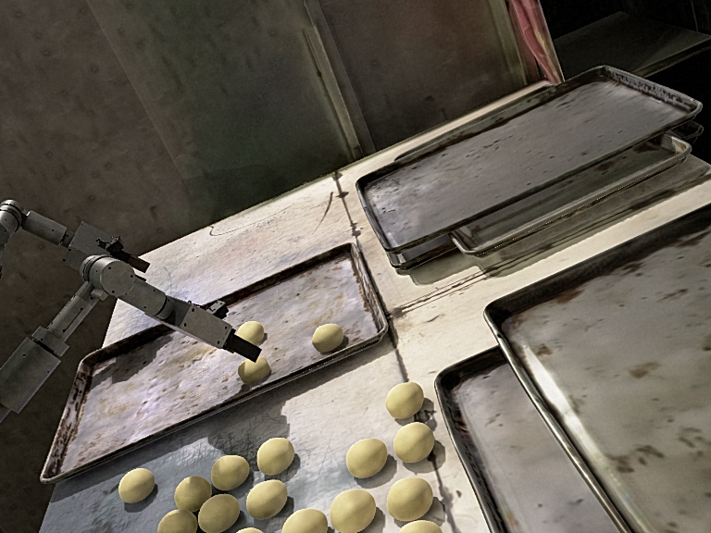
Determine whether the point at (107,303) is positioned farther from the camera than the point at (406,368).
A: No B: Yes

B

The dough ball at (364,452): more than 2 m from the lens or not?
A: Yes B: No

B

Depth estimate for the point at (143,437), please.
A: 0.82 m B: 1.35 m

B

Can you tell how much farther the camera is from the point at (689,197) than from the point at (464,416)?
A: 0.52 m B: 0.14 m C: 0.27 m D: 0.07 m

C

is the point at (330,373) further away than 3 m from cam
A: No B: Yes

A

